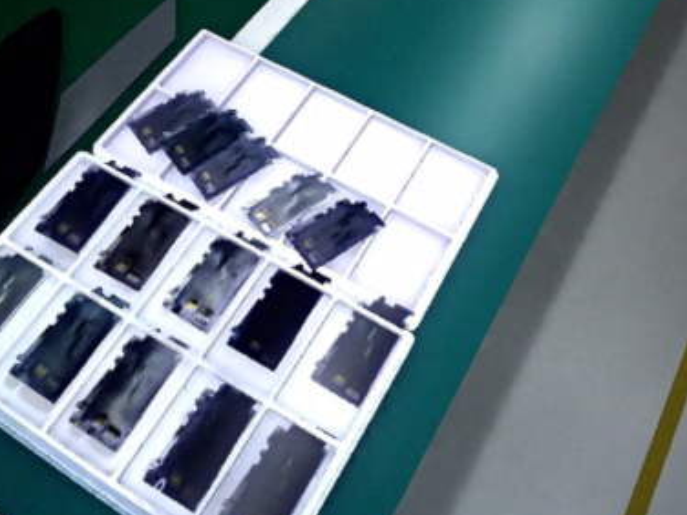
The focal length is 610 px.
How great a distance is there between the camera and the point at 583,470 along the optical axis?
1312mm

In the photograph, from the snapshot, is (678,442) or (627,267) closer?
(678,442)

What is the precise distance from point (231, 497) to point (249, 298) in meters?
0.188

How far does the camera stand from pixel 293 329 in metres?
0.599

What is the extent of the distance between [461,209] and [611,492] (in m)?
0.931

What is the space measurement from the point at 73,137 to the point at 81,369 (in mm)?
296

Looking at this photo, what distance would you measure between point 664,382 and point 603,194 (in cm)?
50.9

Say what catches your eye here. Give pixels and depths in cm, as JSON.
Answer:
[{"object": "black sheet", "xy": [0, 150], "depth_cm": 70.4}, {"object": "white tray", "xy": [318, 128], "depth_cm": 72.1}, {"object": "grey sheet", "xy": [112, 68], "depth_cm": 76.9}]

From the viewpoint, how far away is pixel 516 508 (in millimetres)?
1269

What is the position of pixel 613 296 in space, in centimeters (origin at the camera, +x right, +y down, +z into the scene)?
(65.8, 9.6, 150.1)

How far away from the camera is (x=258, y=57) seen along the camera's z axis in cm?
75.3

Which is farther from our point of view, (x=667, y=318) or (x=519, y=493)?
(x=667, y=318)

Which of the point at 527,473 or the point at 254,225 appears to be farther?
the point at 527,473

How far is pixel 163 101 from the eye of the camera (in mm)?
725

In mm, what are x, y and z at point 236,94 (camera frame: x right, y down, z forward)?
(-128, -196, 736)

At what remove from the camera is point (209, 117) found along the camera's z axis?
0.697 metres

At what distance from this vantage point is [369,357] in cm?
59.2

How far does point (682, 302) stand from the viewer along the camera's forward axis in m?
1.505
